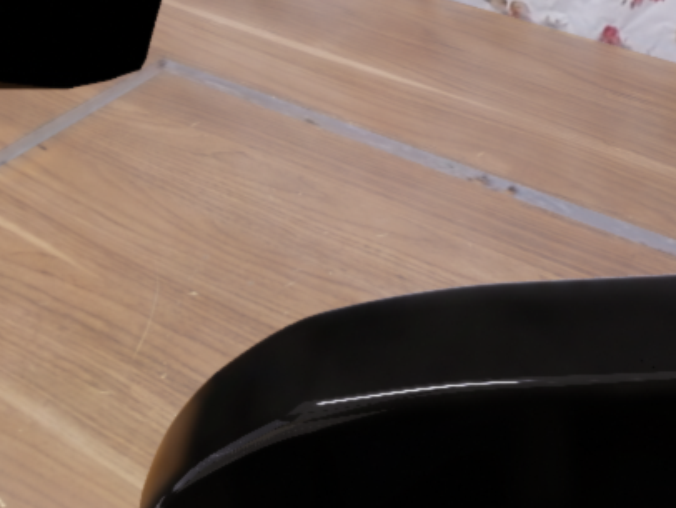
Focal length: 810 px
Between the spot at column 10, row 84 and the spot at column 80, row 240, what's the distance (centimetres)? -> 63.8 cm
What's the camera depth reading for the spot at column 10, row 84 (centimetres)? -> 1.7 cm
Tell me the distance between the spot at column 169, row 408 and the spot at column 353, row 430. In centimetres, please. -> 45.1 cm
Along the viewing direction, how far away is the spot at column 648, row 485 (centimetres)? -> 7.7 cm
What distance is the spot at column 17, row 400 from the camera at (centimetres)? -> 51.8 cm
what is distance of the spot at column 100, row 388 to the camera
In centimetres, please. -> 52.0 cm
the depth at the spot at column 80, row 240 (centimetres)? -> 62.8 cm
